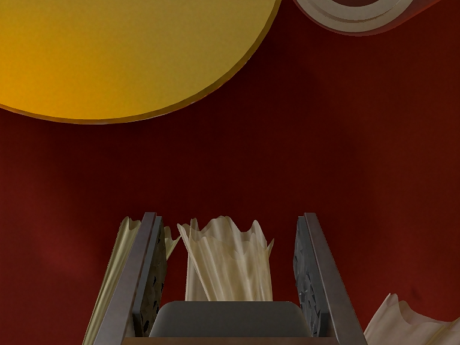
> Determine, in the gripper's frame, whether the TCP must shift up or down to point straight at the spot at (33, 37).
up
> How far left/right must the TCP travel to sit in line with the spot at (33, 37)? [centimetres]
5.9 centimetres left
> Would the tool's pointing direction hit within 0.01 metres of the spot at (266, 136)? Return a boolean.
false
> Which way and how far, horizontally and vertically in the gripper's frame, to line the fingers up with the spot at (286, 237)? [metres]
0.026 metres right, 0.026 metres down
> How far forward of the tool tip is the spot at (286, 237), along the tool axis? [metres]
around 0.035 metres
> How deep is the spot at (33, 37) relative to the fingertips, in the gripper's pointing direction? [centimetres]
around 0.9 centimetres
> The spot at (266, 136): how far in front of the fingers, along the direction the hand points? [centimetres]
around 5.5 centimetres
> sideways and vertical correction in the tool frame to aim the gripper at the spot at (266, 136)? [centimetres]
1.6 centimetres right, 1.6 centimetres up
